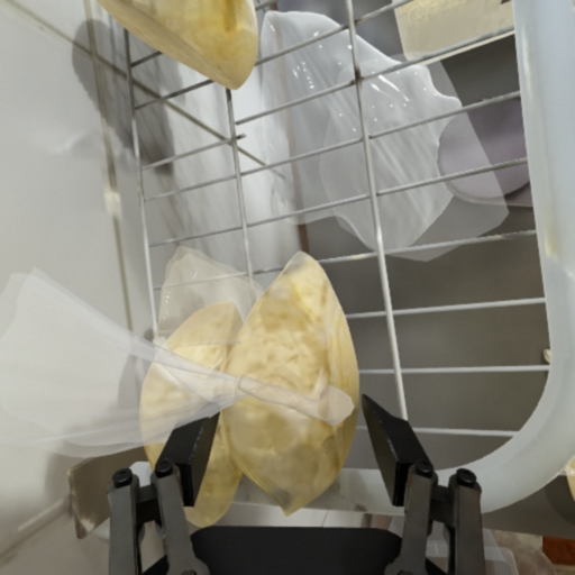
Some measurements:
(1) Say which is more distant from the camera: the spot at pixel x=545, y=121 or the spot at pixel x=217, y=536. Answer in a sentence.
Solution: Of the spot at pixel x=545, y=121 and the spot at pixel x=217, y=536, the more distant from the viewpoint is the spot at pixel x=545, y=121.
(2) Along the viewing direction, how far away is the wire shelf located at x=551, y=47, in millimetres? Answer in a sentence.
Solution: The distance between the lens and the wire shelf located at x=551, y=47 is 148 millimetres.
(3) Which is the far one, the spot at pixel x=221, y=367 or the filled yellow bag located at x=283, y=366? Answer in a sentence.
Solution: For the spot at pixel x=221, y=367 versus the filled yellow bag located at x=283, y=366, the deeper object is the spot at pixel x=221, y=367.
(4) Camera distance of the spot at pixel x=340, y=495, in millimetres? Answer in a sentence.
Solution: The distance from the camera to the spot at pixel x=340, y=495 comes out to 191 millimetres.
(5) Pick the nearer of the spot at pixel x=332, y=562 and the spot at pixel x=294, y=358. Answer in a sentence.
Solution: Comparing the spot at pixel x=332, y=562 with the spot at pixel x=294, y=358, the nearer to the camera is the spot at pixel x=332, y=562.
